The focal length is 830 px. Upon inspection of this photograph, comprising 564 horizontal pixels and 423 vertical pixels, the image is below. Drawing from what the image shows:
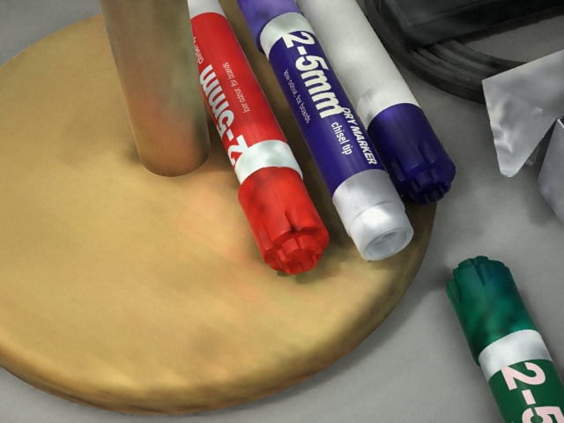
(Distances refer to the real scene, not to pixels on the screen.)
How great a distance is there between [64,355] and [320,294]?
73 mm

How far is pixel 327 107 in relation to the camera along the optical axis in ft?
0.842

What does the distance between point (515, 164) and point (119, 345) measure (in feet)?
0.416

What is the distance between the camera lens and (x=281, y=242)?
0.754ft

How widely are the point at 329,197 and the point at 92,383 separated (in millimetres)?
90

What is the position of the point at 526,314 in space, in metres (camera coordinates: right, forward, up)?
(0.068, 0.230, -0.028)

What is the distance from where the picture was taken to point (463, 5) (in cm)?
29.8

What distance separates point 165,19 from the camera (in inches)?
8.62

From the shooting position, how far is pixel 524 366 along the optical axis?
21.8cm

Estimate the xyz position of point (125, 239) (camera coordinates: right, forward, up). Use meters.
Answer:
(-0.047, 0.252, -0.008)

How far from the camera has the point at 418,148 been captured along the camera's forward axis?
245 millimetres

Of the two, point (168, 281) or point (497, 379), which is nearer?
point (497, 379)

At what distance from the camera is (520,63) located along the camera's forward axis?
0.986 ft

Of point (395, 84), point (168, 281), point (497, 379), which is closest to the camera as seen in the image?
point (497, 379)

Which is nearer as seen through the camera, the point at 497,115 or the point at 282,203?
the point at 282,203

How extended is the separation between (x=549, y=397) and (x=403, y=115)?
0.092 m

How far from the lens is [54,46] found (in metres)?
0.307
